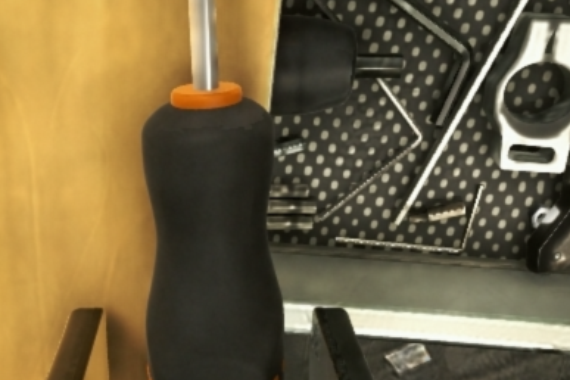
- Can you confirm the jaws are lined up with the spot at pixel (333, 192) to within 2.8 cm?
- No
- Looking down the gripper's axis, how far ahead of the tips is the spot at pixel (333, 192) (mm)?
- Roughly 116 mm
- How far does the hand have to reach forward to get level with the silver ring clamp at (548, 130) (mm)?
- Roughly 100 mm
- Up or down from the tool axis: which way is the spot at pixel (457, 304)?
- Down
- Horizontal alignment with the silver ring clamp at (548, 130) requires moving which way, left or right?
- Right
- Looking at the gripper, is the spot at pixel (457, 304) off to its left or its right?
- Right
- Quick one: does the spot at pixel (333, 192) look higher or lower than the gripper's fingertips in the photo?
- Higher
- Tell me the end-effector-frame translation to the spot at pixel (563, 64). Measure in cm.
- 11.7 cm to the right; 4.4 cm up; 10.0 cm forward
